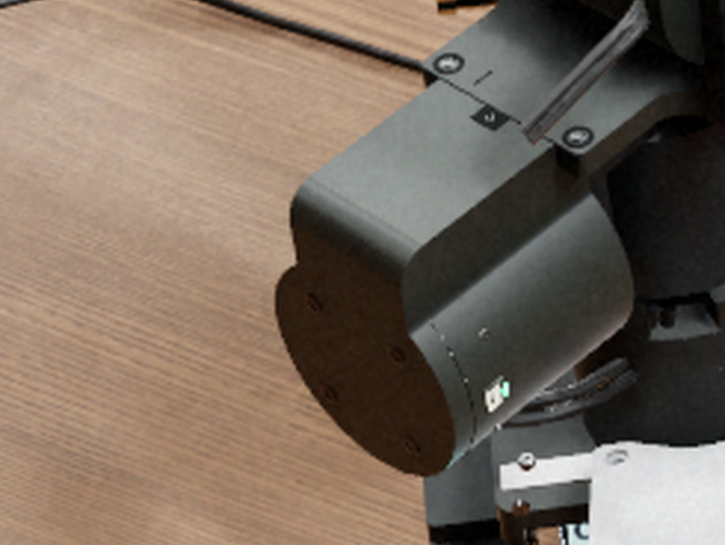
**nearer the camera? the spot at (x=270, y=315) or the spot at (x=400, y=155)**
the spot at (x=400, y=155)

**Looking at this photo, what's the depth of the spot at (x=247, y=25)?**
144 cm

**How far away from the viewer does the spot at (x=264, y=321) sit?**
133 cm

